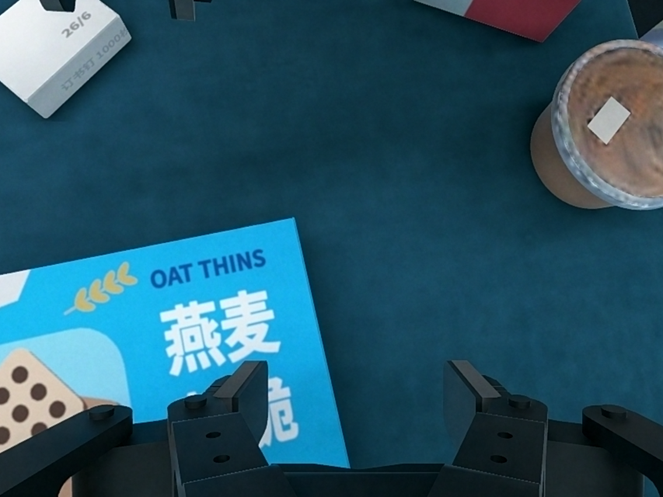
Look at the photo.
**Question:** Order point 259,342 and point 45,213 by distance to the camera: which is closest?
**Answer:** point 259,342

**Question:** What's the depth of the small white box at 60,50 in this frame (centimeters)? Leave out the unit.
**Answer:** 22.7

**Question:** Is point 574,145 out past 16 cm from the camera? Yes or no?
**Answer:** yes

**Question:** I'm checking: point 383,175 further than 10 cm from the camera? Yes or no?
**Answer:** yes

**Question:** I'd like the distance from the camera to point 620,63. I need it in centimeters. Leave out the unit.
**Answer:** 22.7

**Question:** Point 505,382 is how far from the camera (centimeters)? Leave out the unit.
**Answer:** 24.4

